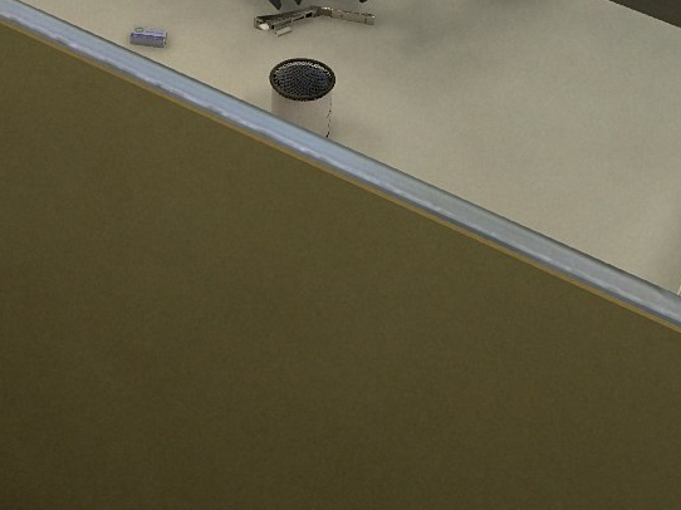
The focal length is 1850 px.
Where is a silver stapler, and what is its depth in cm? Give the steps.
Pixel: (366, 19)
Endpoints: (254, 19), (368, 13)
Apparent span = sqrt((368 - 254)**2 + (19 - 13)**2) = 114 px
True span ~ 17.4 cm
Distance from the camera = focal length * true span / apparent span = 1850 * 17.4 / 114 = 282.4 cm
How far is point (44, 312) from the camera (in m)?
2.620
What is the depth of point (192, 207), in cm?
231.1
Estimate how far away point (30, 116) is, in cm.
239.4
